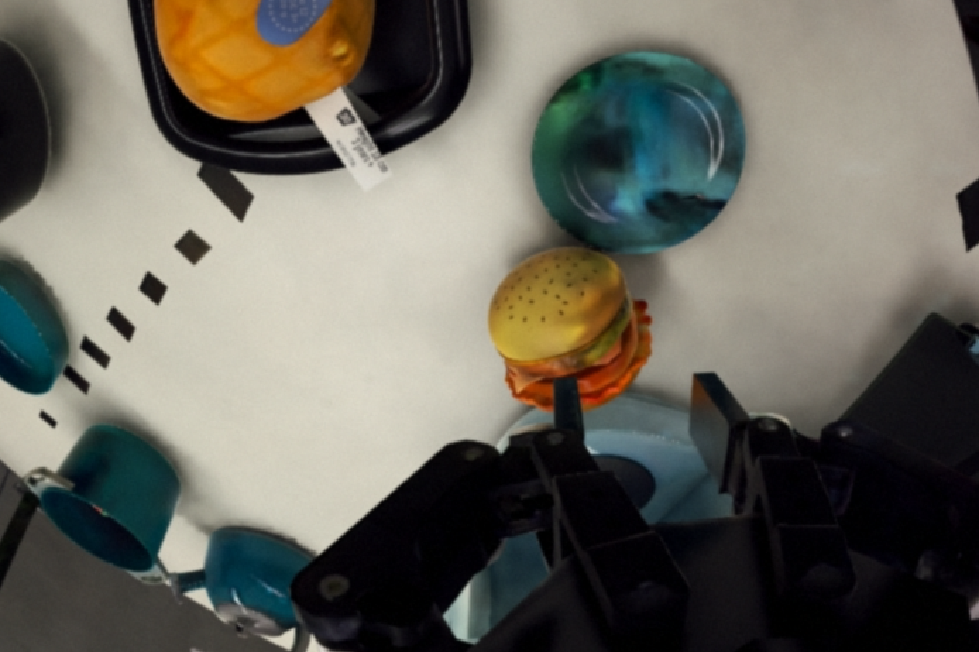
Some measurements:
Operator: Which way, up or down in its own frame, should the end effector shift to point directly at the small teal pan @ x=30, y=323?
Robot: down
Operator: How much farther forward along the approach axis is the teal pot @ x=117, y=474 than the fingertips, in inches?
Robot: 5
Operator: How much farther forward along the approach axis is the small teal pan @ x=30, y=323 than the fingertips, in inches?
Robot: 5
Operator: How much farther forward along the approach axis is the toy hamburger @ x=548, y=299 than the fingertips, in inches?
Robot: 3
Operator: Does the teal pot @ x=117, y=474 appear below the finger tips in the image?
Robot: yes
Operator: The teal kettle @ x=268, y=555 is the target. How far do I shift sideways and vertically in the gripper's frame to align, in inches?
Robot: left by 10 / down by 10
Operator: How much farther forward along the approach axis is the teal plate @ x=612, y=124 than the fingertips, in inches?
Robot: 4
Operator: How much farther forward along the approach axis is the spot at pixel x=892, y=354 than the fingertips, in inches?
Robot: 7
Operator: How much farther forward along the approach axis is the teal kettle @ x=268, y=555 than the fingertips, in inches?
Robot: 8
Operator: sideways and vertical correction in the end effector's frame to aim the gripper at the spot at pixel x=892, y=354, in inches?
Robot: right by 9 / down by 2
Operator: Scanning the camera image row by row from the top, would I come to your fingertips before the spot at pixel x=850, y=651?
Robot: yes
